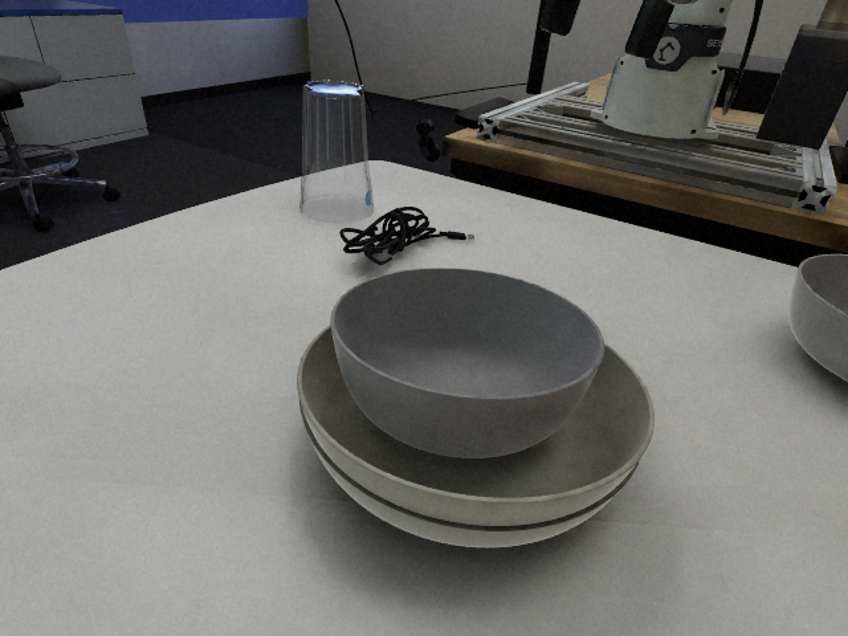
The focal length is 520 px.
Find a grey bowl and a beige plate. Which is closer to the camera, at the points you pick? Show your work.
Grey bowl: at (496, 357), depth ≈ 39.9 cm
Beige plate: at (416, 521), depth ≈ 25.0 cm
Depths: 25.0 < 39.9
Closer to the camera: beige plate
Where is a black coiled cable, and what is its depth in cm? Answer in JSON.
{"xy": [370, 232], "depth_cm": 56.1}
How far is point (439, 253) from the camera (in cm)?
58.3
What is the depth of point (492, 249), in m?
0.600
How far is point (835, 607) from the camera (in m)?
0.270
